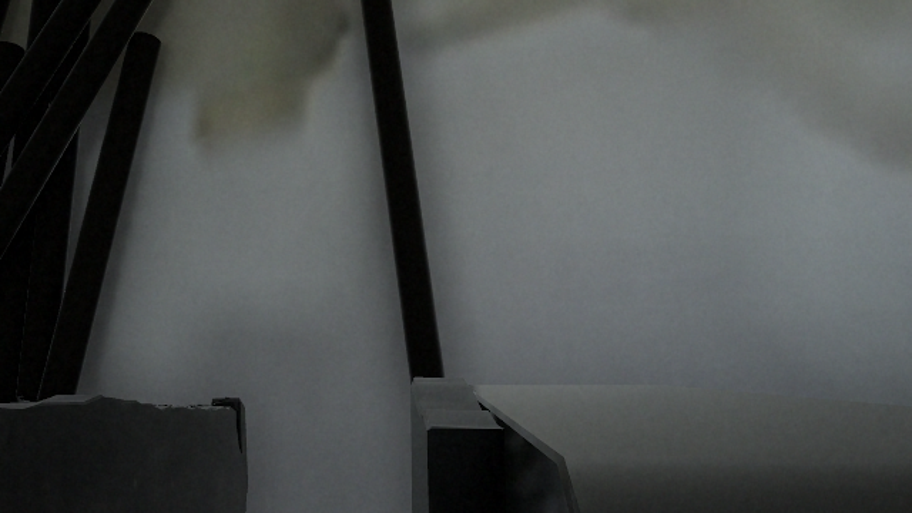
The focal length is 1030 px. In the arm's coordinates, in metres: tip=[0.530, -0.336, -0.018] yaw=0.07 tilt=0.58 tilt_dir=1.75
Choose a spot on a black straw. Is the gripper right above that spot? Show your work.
Black straw: at (50, 54)
Going straight down, the gripper lands at: (374, 492)
Error right in the image ~ -0.042 m
Error up in the image ~ 0.055 m
Image right, in the arm's axes = (cos(yaw), sin(yaw)) = (cos(0.07), sin(0.07)) = (0.998, 0.070)
Image up, in the arm's axes = (-sin(yaw), cos(yaw)) = (-0.070, 0.998)
Move = error right * image right + error up * image up = -0.042 * (0.998, 0.070) + 0.055 * (-0.070, 0.998) = (-0.046, 0.052) m
New position = tip + move = (0.530, -0.336) + (-0.046, 0.052) = (0.484, -0.284) m
Length of the move = sqrt((-0.046)**2 + 0.052**2) = 0.069 m
Lined up (within 0.02 m)? 0.069 >= 0.02, so no
